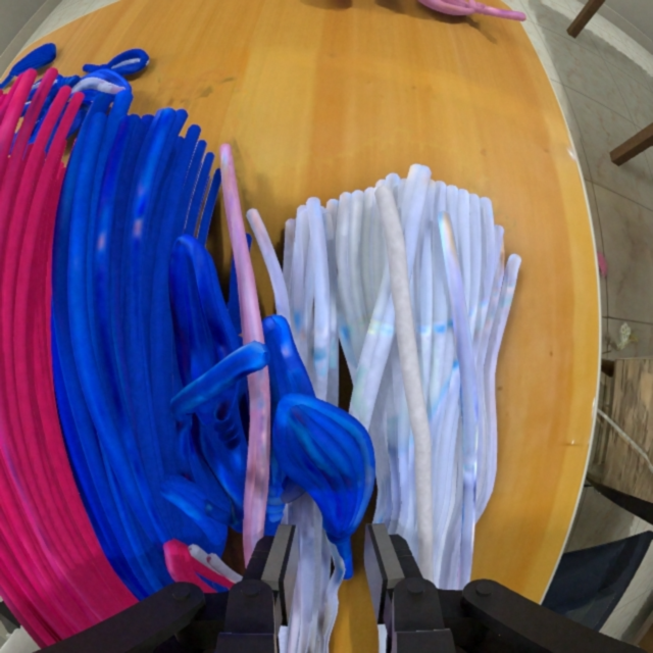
end effector to the blue strand seen at 188,455 axial (centimetres):
1.2
TCP delta to the spot at pixel 568,428 (centimetres; count right and down and forward as positive):
(13.7, -2.9, 3.9)
the spot at pixel 459,540 sideways correction (centimetres; count right as positive):
6.4
tool tip to the spot at pixel 575,471 (centimetres):
15.4
the blue strand seen at 188,455 horizontal side vs hand:
left
camera depth of the spot at pixel 459,540 (centimetres):
12.6
